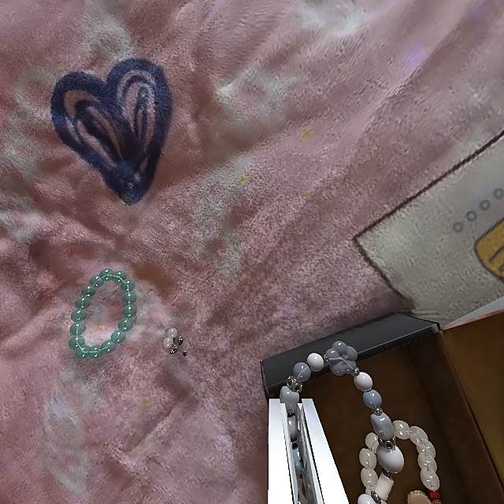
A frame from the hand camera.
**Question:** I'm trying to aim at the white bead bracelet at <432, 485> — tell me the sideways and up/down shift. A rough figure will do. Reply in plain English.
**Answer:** Needs 0.10m right and 0.09m down to point at the white bead bracelet at <432, 485>.

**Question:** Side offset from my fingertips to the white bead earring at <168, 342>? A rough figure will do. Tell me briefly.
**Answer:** 0.08m left.

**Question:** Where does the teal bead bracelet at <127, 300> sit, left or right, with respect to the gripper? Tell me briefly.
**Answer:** Left, no doubt.

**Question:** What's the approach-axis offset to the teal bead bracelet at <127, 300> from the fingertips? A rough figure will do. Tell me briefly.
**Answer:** 0.10m ahead.

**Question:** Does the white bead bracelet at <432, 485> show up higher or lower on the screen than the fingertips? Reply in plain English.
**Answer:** The white bead bracelet at <432, 485> is lower in the photo.

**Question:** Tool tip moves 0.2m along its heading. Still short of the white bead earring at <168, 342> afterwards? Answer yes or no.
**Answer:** no

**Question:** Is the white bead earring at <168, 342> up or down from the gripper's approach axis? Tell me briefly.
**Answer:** The gripper should go down.

